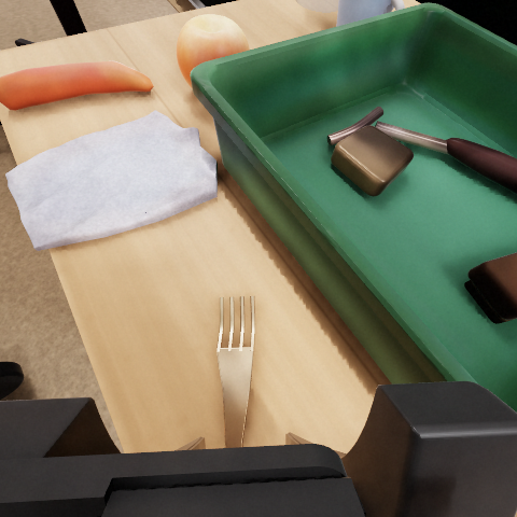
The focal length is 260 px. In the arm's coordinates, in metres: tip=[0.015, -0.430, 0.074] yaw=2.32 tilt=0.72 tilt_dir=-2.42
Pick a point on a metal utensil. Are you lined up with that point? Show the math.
Metal utensil: at (241, 368)
Going straight down, the gripper lands at: (245, 438)
Error right in the image ~ -0.002 m
Error up in the image ~ 0.036 m
Image right, in the arm's axes = (cos(yaw), sin(yaw)) = (cos(2.32), sin(2.32)) = (-0.681, 0.732)
Image up, in the arm's axes = (-sin(yaw), cos(yaw)) = (-0.732, -0.681)
Move = error right * image right + error up * image up = -0.002 * (-0.681, 0.732) + 0.036 * (-0.732, -0.681) = (-0.025, -0.026) m
Target = tip + move = (0.015, -0.430) + (-0.025, -0.026) = (-0.010, -0.456) m
Length of the move = sqrt((-0.025)**2 + (-0.026)**2) = 0.036 m
Lined up (within 0.02 m)? 0.036 >= 0.02, so no
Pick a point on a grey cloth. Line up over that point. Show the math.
Grey cloth: at (122, 186)
Going straight down, the gripper lands at: (245, 438)
Error right in the image ~ -0.095 m
Error up in the image ~ 0.173 m
Image right, in the arm's axes = (cos(yaw), sin(yaw)) = (cos(2.32), sin(2.32)) = (-0.681, 0.732)
Image up, in the arm's axes = (-sin(yaw), cos(yaw)) = (-0.732, -0.681)
Move = error right * image right + error up * image up = -0.095 * (-0.681, 0.732) + 0.173 * (-0.732, -0.681) = (-0.062, -0.187) m
Target = tip + move = (0.015, -0.430) + (-0.062, -0.187) = (-0.047, -0.617) m
Length of the move = sqrt((-0.062)**2 + (-0.187)**2) = 0.197 m
Already lined up (within 0.02 m)? 0.197 >= 0.02, so no
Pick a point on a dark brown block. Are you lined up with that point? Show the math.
Dark brown block: at (515, 294)
Going straight down, the gripper lands at: (245, 438)
Error right in the image ~ 0.169 m
Error up in the image ~ 0.071 m
Image right, in the arm's axes = (cos(yaw), sin(yaw)) = (cos(2.32), sin(2.32)) = (-0.681, 0.732)
Image up, in the arm's axes = (-sin(yaw), cos(yaw)) = (-0.732, -0.681)
Move = error right * image right + error up * image up = 0.169 * (-0.681, 0.732) + 0.071 * (-0.732, -0.681) = (-0.167, 0.075) m
Target = tip + move = (0.015, -0.430) + (-0.167, 0.075) = (-0.152, -0.355) m
Length of the move = sqrt((-0.167)**2 + 0.075**2) = 0.183 m
Lined up (within 0.02 m)? 0.183 >= 0.02, so no
